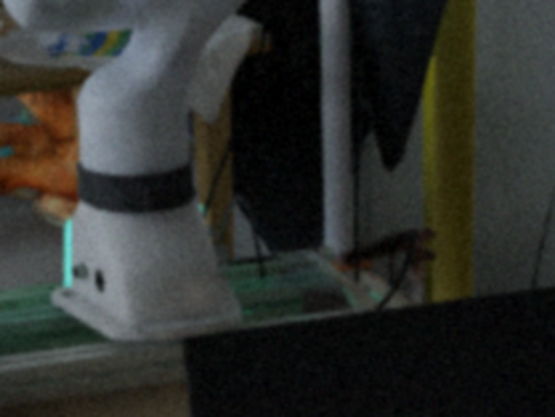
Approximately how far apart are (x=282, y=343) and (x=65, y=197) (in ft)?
6.873

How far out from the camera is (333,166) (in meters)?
3.101

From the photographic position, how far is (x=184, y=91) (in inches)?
90.42

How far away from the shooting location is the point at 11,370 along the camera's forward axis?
2185 mm

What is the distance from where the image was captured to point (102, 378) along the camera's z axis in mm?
2221

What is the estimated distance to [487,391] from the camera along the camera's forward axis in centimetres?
167.5

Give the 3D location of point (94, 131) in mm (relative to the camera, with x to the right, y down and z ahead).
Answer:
(-184, -77, 2287)

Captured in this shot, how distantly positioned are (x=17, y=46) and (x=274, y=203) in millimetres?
719

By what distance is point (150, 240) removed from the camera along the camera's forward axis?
2264 millimetres

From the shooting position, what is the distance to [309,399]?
1.630 metres

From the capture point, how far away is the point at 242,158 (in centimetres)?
331.3

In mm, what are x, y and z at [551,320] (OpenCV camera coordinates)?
(203, 83, 1691)

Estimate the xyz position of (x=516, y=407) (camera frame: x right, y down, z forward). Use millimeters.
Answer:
(177, 147, 1683)

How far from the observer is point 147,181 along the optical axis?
227.9cm
